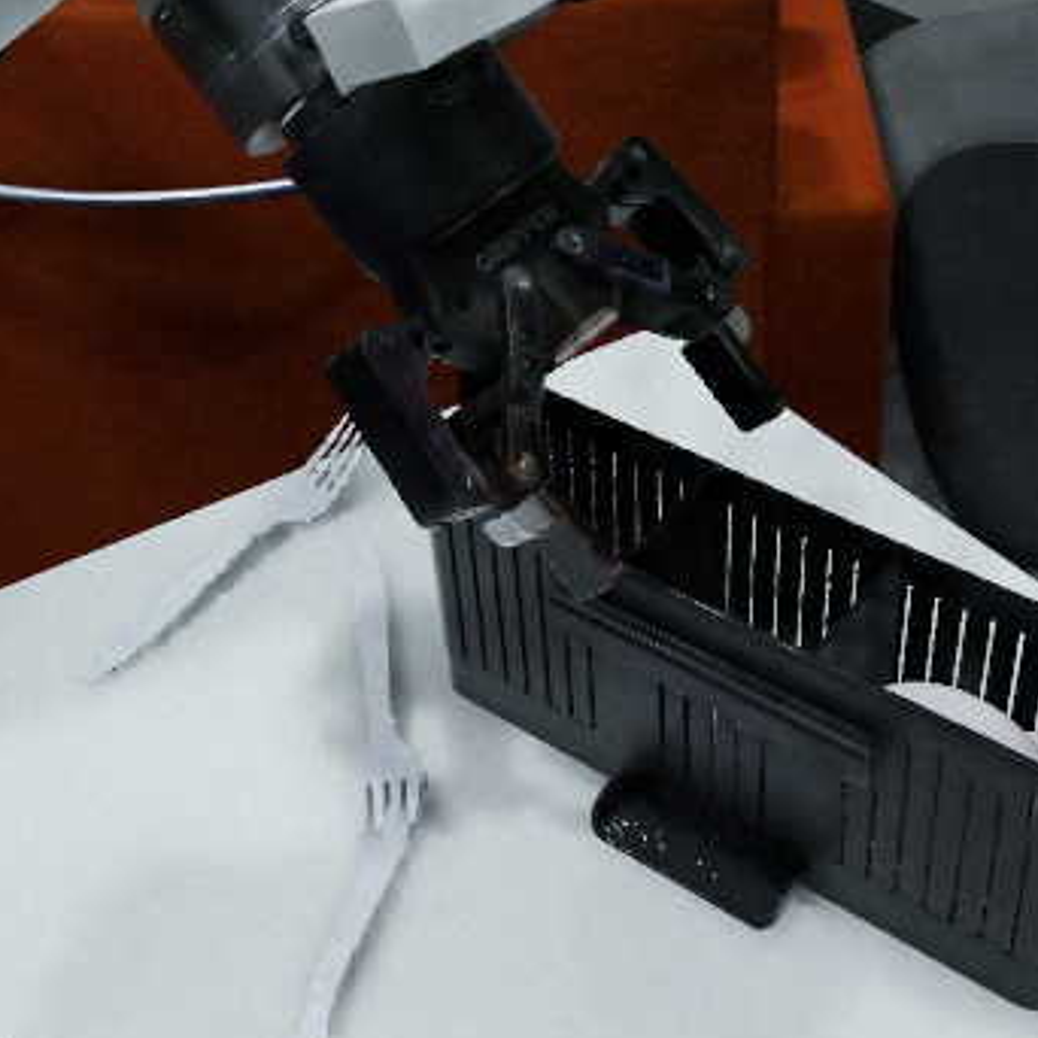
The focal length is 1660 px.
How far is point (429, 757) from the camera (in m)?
0.613
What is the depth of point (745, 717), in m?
0.519
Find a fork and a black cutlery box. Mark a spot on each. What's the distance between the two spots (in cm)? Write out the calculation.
Fork: pixel (386, 745), depth ≈ 61.3 cm
Black cutlery box: pixel (638, 635), depth ≈ 53.4 cm
Gap across the image ≈ 11.0 cm
Depth gap = 61.3 − 53.4 = 7.9 cm
Distance = √(gap across the image² + depth gap²) = √(11.0² + 7.9²) = 13.5 cm
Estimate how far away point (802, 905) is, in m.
0.558
